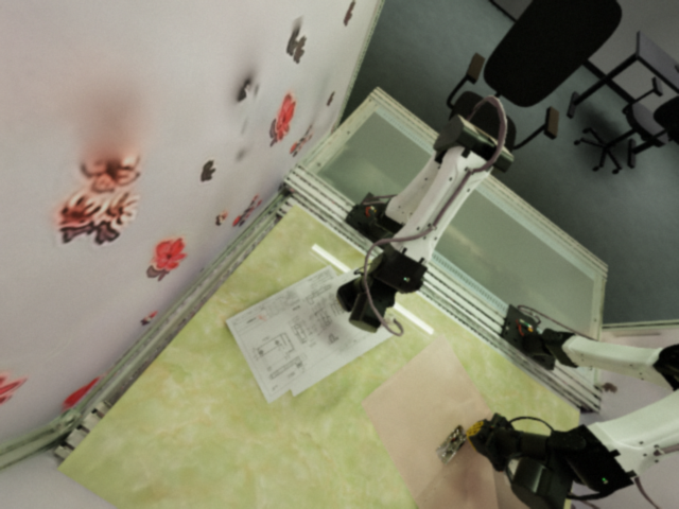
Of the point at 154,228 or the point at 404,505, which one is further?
the point at 404,505

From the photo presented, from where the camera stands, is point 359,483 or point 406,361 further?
point 406,361

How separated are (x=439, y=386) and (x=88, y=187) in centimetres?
80.5

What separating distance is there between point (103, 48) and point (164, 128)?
0.10m

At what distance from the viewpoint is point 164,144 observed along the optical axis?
31.3 centimetres

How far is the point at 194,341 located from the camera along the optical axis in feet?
1.84

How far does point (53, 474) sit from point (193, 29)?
2.311 ft

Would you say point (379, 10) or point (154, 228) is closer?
point (154, 228)

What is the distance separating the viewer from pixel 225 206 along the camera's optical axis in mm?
554

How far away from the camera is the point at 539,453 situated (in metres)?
0.49

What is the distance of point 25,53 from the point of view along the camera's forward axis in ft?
0.55

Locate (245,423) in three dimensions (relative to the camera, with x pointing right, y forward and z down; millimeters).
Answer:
(-199, 540, 358)

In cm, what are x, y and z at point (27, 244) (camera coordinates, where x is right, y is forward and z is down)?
(-29.9, 24.4, -1.0)

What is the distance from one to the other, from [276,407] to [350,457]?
0.669 ft

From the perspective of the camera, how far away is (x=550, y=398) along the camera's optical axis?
0.79 m

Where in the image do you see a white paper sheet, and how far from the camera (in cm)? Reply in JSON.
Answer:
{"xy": [255, 333], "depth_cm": 60.0}

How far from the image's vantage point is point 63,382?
1.417ft

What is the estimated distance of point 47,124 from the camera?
201 mm
